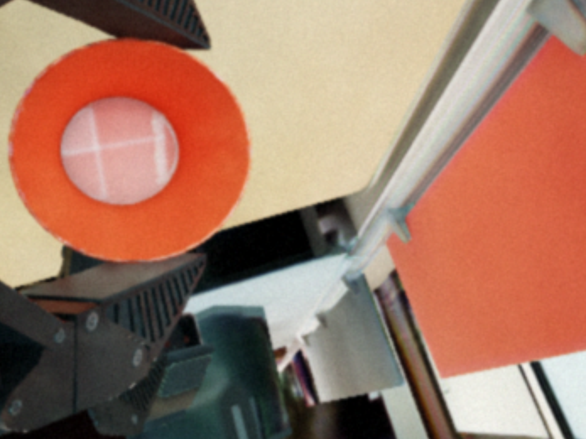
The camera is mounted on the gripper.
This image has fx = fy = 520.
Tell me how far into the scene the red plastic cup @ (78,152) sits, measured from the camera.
25.2 cm

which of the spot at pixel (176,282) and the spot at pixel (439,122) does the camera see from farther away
the spot at pixel (439,122)

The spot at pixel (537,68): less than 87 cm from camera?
yes

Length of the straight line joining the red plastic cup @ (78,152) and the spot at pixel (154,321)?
11.7 cm

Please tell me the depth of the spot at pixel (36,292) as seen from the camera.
14.9 cm

